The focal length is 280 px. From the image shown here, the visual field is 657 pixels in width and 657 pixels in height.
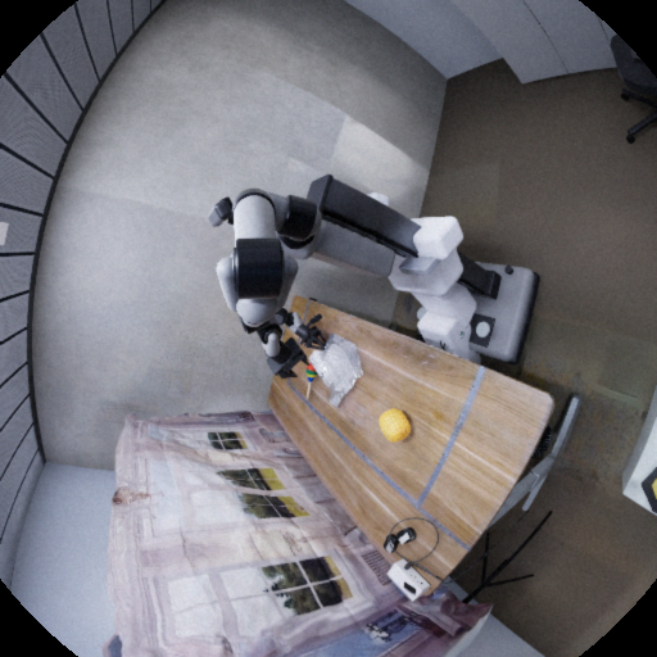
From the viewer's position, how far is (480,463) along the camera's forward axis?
59.9cm

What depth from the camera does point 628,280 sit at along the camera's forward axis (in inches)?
30.71

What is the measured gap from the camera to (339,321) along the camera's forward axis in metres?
1.261

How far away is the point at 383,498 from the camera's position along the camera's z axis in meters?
0.842

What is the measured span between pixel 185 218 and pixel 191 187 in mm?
172

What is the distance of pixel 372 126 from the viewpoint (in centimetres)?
166.2

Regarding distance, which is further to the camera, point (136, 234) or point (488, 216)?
point (488, 216)

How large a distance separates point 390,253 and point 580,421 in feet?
3.913

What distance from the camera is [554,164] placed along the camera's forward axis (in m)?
1.106

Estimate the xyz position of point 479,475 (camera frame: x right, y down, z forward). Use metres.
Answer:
(0.387, 0.377, 0.592)

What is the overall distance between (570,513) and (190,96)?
9.556 feet

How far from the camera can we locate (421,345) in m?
0.852

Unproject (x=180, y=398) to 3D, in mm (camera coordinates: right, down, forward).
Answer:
(-889, 420, 1514)

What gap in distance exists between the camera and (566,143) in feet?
3.330

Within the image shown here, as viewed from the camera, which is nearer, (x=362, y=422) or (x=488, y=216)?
(x=362, y=422)

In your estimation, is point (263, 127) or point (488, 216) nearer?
point (263, 127)

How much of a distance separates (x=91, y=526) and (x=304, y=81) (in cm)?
293.2
